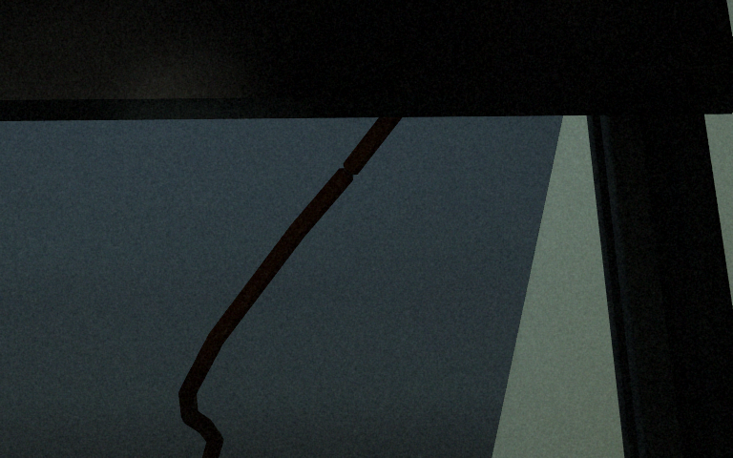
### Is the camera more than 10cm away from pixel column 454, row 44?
Yes.

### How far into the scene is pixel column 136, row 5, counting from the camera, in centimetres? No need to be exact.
Approx. 33cm.

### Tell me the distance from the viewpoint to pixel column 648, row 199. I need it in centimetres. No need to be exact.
Approx. 32cm.

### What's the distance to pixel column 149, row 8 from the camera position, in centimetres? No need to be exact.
Approx. 33cm.

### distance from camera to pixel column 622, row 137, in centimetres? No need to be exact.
Approx. 33cm.

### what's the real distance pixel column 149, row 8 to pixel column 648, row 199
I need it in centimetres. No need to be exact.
Approx. 11cm.

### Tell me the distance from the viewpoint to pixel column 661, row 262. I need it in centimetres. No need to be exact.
Approx. 32cm.

